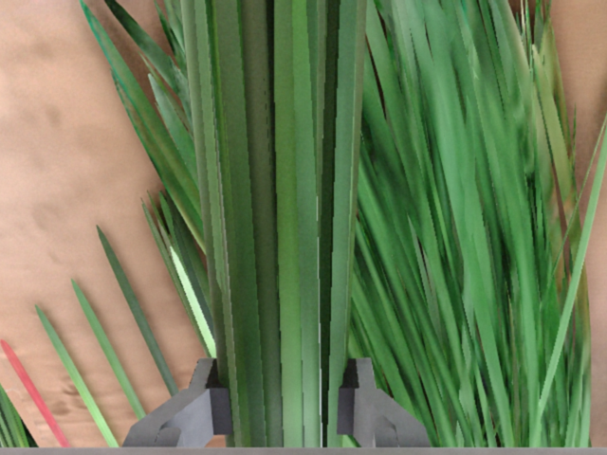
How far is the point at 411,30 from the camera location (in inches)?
7.54

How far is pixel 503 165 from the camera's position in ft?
0.712

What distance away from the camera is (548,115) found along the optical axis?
0.702 feet

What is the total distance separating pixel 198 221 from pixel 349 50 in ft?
0.482

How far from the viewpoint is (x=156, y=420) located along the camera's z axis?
0.448 feet

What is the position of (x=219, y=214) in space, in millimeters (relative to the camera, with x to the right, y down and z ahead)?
(-21, -3, 128)

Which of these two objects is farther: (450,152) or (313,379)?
(450,152)

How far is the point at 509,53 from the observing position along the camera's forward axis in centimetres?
20.1

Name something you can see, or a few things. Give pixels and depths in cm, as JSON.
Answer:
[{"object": "red strip", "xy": [45, 410], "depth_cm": 29.8}, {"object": "single green leaf", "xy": [96, 411], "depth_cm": 29.8}]

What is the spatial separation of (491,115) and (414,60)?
0.043 m

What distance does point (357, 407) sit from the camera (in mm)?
150

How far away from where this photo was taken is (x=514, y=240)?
0.226 m

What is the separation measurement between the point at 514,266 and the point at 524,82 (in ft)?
0.270

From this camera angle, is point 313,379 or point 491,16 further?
point 491,16

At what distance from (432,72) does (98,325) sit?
0.694 ft

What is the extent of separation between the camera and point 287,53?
109mm

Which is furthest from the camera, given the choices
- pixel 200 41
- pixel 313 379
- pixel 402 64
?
pixel 402 64

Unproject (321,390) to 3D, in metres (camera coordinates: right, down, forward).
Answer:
(0.005, 0.048, 0.148)
